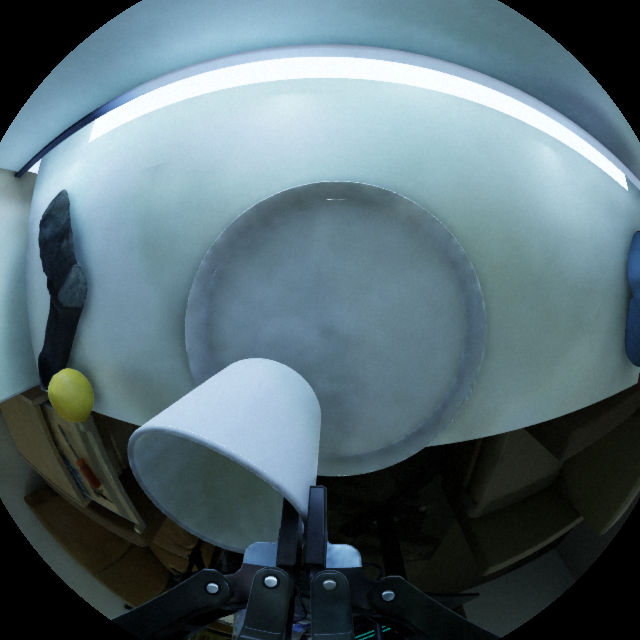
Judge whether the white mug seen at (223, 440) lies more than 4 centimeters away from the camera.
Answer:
Yes
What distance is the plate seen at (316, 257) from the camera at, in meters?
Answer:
Looks like 0.197 meters.
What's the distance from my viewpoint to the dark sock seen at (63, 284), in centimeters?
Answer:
It's roughly 18.7 centimeters from the lens.
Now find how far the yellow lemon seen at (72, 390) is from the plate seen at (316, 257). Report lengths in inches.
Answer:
About 12.8 inches.
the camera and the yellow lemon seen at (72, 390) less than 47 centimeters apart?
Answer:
Yes
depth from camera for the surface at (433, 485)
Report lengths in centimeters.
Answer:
Around 114.2 centimeters.
